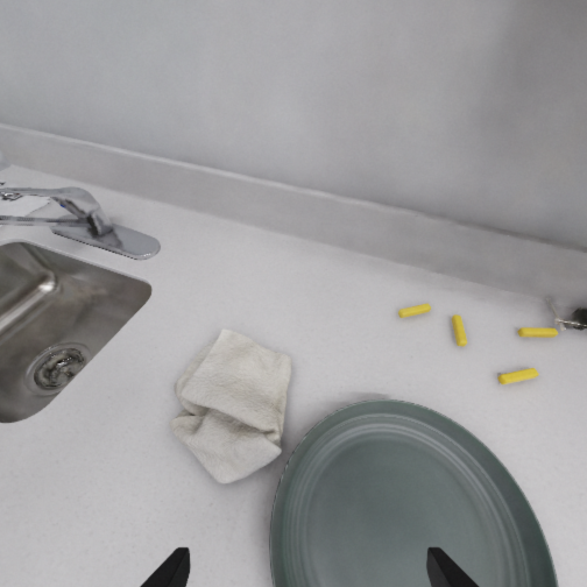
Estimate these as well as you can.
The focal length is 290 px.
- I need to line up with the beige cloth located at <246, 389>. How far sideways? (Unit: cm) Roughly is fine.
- left 7 cm
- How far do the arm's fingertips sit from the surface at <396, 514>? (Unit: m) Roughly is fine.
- approximately 0.24 m
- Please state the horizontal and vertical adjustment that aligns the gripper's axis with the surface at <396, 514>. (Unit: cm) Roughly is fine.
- right 9 cm, then down 14 cm
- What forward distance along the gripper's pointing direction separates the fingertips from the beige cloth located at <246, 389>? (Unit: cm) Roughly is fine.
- approximately 24 cm
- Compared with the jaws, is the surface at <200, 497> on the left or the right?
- left
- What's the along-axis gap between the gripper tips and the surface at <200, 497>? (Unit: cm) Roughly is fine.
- approximately 18 cm
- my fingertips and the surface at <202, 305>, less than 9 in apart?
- nope
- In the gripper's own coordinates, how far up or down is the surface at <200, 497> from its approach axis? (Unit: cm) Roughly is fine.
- down 13 cm
